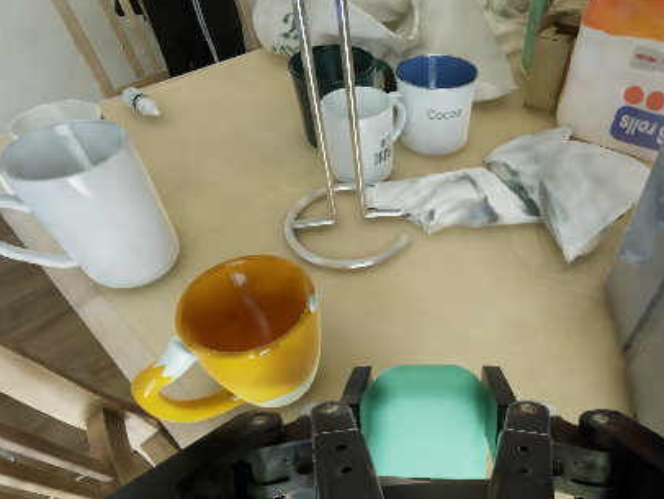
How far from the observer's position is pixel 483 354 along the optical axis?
1.107 feet

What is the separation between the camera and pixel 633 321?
0.299 meters

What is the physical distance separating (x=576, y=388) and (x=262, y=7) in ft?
2.491

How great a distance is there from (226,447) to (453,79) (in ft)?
1.849

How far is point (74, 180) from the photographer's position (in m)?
0.368

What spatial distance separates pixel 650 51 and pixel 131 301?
58.7 cm

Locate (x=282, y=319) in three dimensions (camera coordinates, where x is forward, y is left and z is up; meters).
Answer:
(0.355, 0.031, -0.060)

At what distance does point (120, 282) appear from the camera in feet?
1.434

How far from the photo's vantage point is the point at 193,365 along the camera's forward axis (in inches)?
14.76

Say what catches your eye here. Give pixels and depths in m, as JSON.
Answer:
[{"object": "crumpled white sheet", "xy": [591, 192], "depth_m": 0.392}, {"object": "white cloth", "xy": [417, 197], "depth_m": 0.470}, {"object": "tall white mug", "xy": [61, 164], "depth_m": 0.441}]

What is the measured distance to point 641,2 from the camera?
434 mm

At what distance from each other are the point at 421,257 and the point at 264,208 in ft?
0.616

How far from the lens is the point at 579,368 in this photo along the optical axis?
0.312 meters

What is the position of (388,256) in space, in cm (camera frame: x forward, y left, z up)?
(42.9, -6.3, -1.2)

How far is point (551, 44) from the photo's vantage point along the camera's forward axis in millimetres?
556
